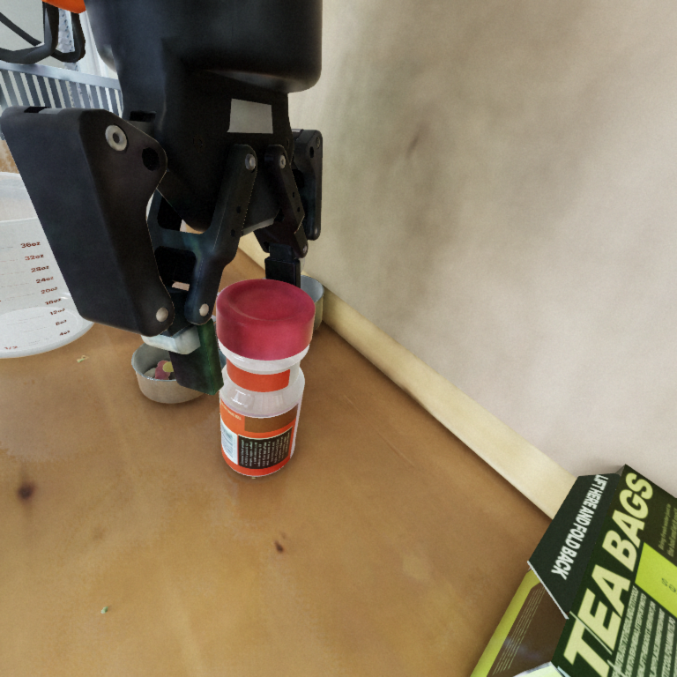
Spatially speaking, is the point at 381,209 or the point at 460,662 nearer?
the point at 460,662

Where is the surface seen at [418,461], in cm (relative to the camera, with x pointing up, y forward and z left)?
(-10.0, 25.9, -6.5)

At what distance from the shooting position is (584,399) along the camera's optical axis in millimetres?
203

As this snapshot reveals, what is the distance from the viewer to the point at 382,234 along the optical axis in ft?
0.977

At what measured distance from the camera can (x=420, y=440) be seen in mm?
277

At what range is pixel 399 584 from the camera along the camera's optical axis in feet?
0.617

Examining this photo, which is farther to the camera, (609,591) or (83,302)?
(609,591)

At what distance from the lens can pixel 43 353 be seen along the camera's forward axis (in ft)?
0.917

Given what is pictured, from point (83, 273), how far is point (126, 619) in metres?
0.171

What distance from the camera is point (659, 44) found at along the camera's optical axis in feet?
0.497

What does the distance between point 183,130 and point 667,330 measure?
23.9 cm

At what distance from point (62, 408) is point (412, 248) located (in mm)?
304

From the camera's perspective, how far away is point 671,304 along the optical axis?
0.166 m

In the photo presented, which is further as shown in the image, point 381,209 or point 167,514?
point 381,209

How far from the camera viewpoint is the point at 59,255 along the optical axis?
91mm

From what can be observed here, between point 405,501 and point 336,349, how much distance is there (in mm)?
174

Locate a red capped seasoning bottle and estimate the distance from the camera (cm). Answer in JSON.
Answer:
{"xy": [251, 413], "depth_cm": 18.3}

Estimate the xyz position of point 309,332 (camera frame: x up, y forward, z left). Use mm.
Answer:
(3, 172, 15)
